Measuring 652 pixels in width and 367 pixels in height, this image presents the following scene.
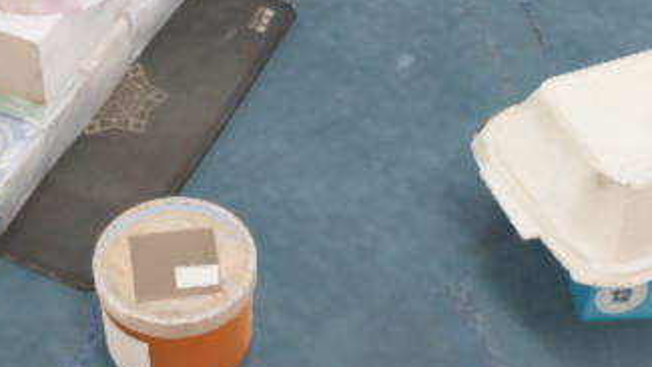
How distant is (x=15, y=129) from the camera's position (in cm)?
75.8

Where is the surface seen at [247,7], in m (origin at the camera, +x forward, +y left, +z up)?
(0.906, 0.055, 0.124)

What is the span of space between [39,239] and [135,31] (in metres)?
0.166

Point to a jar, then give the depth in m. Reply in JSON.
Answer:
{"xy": [195, 361], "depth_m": 0.674}

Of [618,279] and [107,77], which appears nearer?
[618,279]

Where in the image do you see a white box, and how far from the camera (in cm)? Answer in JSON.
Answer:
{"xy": [51, 43], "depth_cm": 74.8}

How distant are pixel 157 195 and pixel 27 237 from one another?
8.2 cm

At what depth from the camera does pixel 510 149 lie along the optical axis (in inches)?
27.97

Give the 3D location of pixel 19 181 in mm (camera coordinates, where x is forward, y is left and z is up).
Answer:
(748, 179, 1)

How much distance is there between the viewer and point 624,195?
0.649m

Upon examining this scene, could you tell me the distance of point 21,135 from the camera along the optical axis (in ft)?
2.476

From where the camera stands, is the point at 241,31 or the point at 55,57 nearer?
the point at 55,57

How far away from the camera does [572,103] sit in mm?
685

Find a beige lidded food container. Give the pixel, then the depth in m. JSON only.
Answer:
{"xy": [634, 193], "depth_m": 0.649}

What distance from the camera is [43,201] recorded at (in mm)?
776

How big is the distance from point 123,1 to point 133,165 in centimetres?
10.9

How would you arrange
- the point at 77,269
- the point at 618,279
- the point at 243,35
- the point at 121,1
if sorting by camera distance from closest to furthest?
the point at 618,279 < the point at 77,269 < the point at 121,1 < the point at 243,35

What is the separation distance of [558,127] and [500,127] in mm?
51

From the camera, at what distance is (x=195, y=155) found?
2.649 ft

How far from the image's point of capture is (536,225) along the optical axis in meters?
0.688
